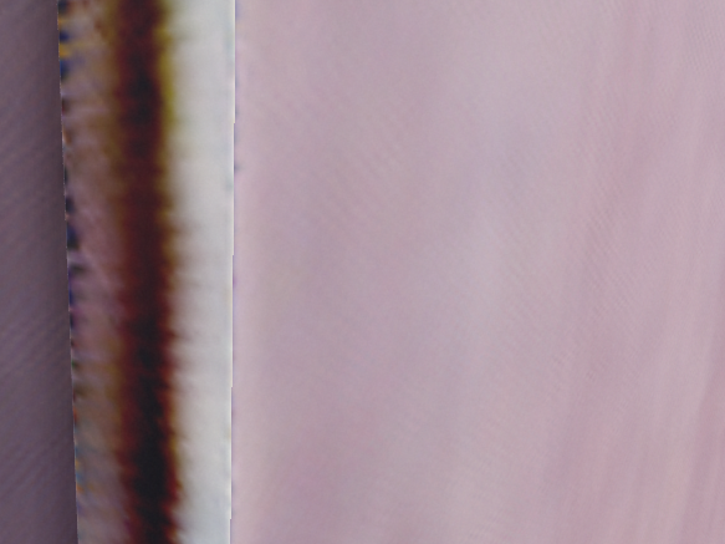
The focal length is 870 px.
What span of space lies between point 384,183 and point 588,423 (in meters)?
0.064

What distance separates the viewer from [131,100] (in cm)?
6.3

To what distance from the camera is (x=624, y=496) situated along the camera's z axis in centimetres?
14.1

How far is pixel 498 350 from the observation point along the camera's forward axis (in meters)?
0.095

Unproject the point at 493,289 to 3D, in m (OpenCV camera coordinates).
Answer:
(0.013, 0.002, 0.092)

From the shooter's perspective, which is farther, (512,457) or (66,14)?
(512,457)

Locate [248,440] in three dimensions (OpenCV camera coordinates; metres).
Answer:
(-0.008, 0.012, 0.063)

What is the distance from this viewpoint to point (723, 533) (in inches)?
8.23

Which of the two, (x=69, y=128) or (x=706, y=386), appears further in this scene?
(x=706, y=386)

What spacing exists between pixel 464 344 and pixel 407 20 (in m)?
0.033

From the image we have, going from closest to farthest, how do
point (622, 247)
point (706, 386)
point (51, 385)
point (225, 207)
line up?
1. point (225, 207)
2. point (51, 385)
3. point (622, 247)
4. point (706, 386)

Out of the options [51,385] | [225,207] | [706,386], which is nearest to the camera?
[225,207]

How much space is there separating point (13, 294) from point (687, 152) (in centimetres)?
10.3

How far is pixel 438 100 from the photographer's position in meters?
0.078

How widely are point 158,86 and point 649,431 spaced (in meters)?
0.112

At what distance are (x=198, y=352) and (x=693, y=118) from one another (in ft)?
0.334

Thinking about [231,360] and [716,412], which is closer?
[231,360]

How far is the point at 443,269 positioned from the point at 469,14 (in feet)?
0.075

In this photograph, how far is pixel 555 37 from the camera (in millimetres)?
95

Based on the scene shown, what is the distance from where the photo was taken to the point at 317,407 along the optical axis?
0.228 feet

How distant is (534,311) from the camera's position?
10.1cm

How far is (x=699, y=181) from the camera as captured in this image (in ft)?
0.480

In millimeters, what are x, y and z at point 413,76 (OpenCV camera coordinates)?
(4, -16, 74)
